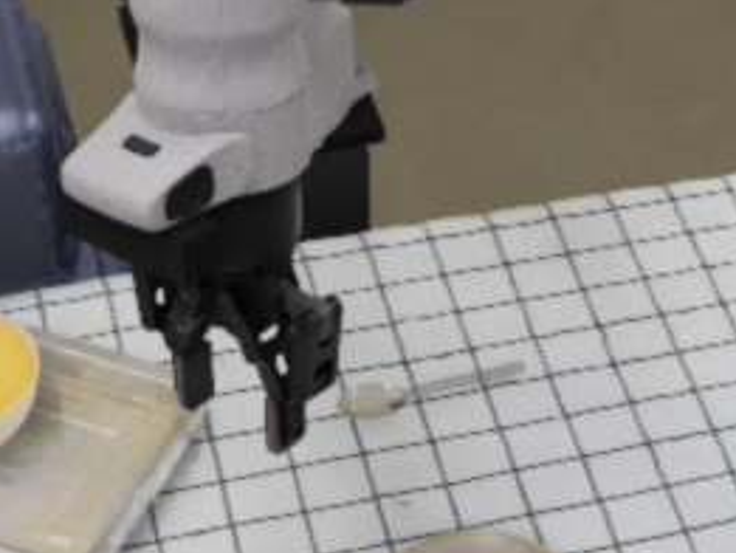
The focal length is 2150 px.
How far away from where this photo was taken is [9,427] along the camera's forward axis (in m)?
1.39

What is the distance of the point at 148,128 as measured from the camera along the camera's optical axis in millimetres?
1079

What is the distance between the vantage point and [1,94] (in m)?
1.64

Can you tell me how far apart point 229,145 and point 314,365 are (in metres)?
0.14

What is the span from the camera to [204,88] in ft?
3.47

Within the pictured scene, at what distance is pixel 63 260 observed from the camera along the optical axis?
1728mm

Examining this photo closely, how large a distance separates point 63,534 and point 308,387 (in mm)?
297

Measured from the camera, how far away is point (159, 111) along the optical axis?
107.3cm

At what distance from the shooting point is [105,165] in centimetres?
106.5

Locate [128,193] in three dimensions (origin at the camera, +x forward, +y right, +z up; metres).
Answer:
(1.049, -0.115, 0.040)

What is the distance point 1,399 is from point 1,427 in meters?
0.02

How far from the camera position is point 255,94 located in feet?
3.48

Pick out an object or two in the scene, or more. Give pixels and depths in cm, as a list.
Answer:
- grey spoon (368, 402): 144.8 cm

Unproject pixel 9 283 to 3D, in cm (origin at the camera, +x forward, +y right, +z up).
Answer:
(171.9, -28.1, -0.5)
